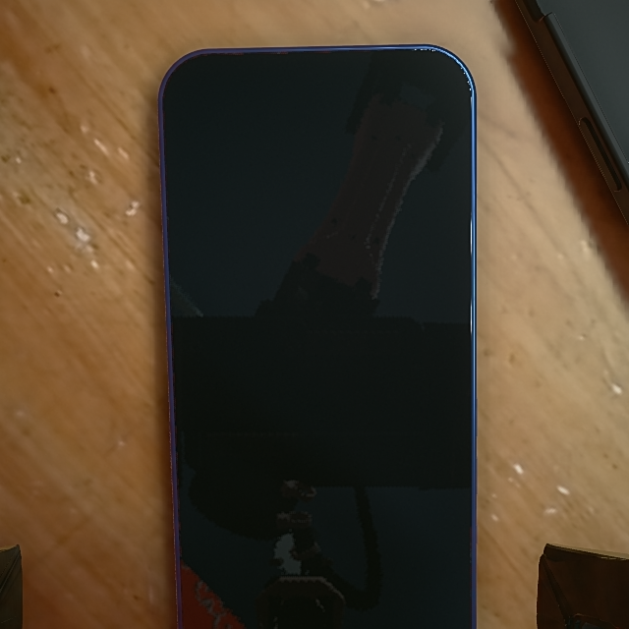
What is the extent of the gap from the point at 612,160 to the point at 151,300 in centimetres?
11.0

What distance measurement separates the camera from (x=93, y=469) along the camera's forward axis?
0.531 ft

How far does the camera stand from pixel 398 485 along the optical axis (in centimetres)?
15.0

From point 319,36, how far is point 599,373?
0.345ft

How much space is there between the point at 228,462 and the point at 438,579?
5.7 cm

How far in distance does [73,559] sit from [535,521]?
0.386 ft

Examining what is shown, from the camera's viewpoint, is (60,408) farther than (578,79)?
Yes

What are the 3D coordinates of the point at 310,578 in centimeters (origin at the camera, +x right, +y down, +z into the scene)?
(-0.1, 6.3, 15.2)

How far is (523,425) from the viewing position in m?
0.16

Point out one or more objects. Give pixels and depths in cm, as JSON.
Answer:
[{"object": "black phone", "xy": [336, 478], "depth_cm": 15.0}]

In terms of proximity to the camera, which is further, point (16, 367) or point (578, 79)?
point (16, 367)

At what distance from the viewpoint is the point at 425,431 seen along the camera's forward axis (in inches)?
5.88

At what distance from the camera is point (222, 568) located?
152 millimetres

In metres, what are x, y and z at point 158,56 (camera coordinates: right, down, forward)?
(-0.037, -0.061, 0.151)

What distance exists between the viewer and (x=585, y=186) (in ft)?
0.50

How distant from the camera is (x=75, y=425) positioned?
6.33 inches

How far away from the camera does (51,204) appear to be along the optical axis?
0.509 feet
